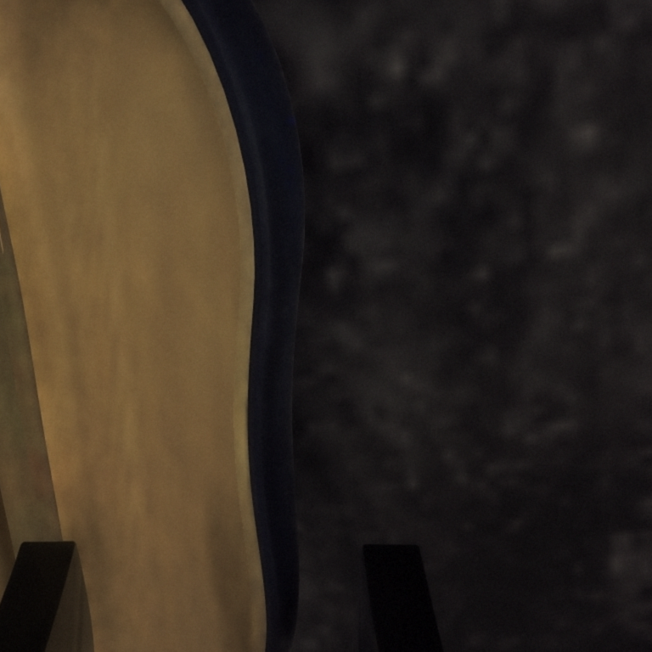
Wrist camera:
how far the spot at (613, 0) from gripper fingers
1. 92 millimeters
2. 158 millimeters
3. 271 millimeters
1
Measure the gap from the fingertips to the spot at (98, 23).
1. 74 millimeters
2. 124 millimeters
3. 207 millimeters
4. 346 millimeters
1
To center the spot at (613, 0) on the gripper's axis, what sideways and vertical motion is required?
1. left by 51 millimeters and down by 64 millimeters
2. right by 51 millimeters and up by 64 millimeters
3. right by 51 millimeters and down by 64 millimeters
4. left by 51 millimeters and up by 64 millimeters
2
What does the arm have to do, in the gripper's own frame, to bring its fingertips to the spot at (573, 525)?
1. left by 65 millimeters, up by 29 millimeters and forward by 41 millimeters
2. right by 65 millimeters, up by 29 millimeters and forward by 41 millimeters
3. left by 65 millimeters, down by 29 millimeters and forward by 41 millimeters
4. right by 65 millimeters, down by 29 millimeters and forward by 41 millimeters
4
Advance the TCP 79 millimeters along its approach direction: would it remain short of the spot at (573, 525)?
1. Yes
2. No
2
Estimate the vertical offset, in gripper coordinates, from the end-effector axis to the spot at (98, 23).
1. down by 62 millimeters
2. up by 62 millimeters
2
